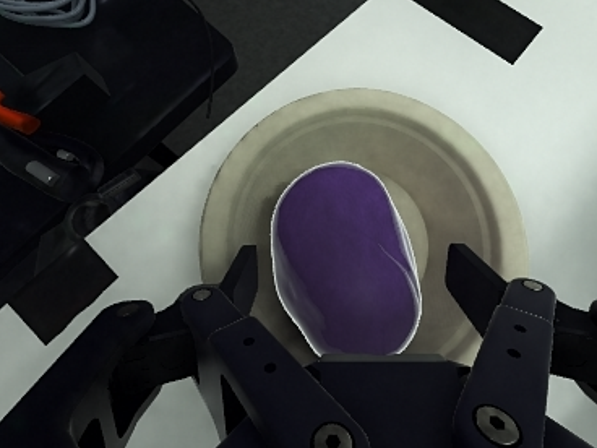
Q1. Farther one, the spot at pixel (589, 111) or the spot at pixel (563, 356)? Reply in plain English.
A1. Looks like the spot at pixel (589, 111).

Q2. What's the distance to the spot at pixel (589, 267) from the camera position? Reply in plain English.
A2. About 16.9 cm from the camera.

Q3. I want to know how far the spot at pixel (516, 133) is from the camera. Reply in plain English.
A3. 18.3 cm or so.

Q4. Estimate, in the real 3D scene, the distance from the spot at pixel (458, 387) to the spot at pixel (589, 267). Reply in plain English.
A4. Around 17.2 cm, point to point.

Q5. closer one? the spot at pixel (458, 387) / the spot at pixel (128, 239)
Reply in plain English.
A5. The spot at pixel (458, 387), it seems.

